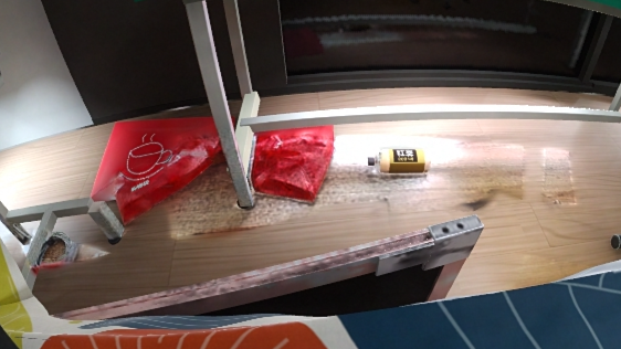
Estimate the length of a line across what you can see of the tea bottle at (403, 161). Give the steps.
Real size ≈ 21.4 cm
Opposite edges: (367, 161), (430, 161)
Size in the image = 430 - 367 = 63 px
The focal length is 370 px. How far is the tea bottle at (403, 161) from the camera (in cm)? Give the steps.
Distance from the camera = focal length * real size / size in the image = 370 * 21.4 / 63 = 125.7 cm
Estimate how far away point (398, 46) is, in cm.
154.5
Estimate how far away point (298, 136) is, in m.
1.35
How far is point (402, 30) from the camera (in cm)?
147.9
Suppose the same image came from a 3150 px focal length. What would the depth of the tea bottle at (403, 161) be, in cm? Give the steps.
Distance from the camera = focal length * real size / size in the image = 3150 * 21.4 / 63 = 1070.0 cm
